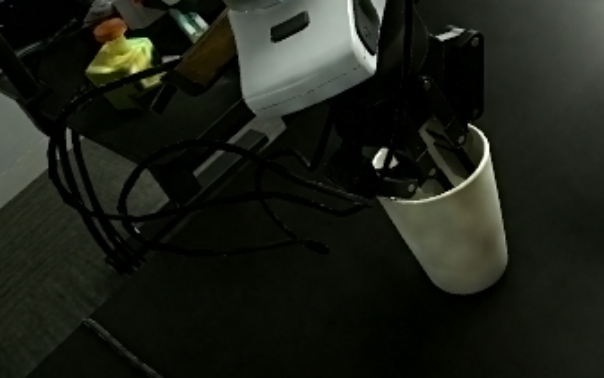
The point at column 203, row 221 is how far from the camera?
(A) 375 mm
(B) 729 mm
(B) 729 mm
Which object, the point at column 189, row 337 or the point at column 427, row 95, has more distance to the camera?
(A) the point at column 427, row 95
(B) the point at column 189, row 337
(B) the point at column 189, row 337
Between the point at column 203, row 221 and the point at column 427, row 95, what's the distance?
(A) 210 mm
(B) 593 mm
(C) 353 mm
(C) 353 mm
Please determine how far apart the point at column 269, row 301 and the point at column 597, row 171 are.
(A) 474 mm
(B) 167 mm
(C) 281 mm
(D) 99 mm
(C) 281 mm
